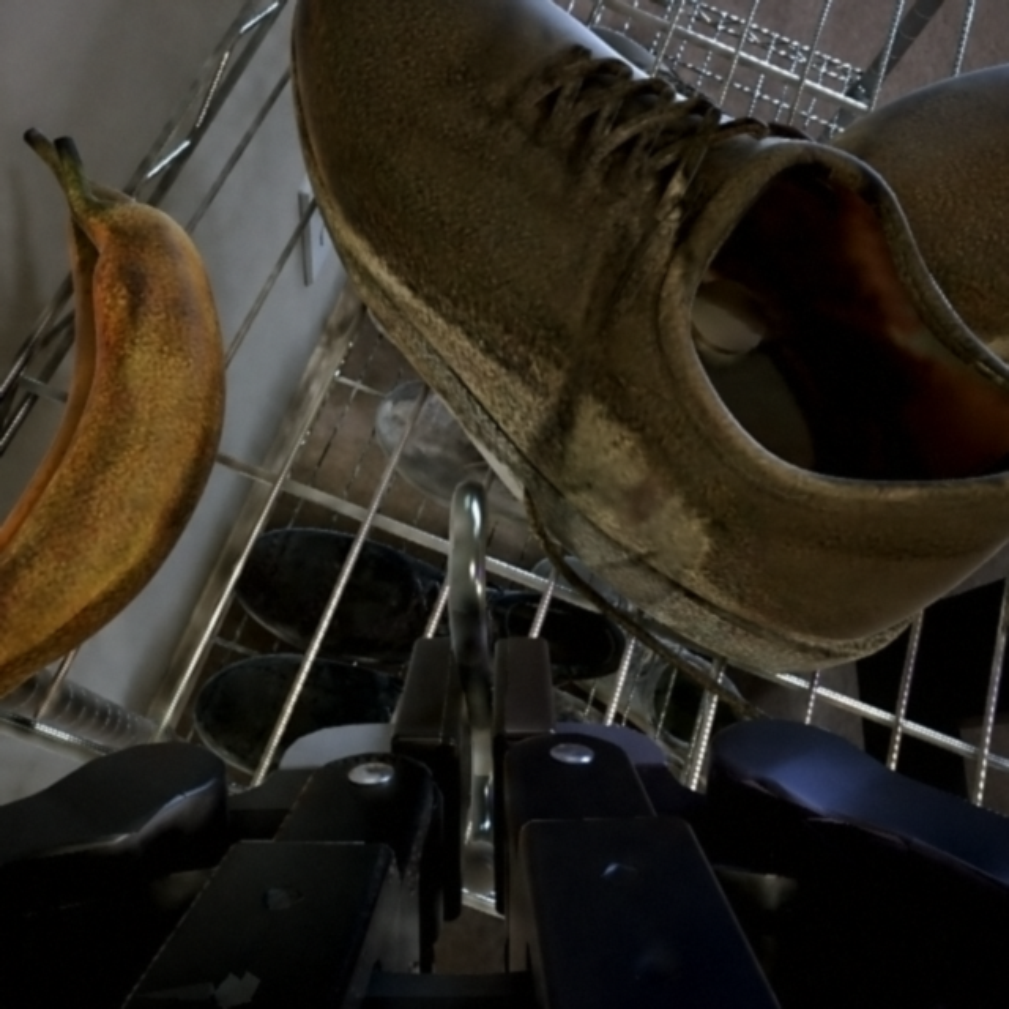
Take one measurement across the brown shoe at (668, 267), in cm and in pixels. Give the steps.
Real size ~ 12.6 cm
Endpoints: (455, 420), (834, 148)
Apparent size = sqrt((834 - 455)**2 + (420 - 148)**2) = 467 px
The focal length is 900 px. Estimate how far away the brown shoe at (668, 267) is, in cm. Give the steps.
Depth = focal length * real size / apparent size = 900 * 12.6 / 467 = 24.3 cm
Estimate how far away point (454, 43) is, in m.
0.26
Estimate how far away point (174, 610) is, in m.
0.69
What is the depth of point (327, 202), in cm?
28.7
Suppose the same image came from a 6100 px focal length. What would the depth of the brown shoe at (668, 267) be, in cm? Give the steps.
Depth = focal length * real size / apparent size = 6100 * 12.6 / 467 = 164.6 cm
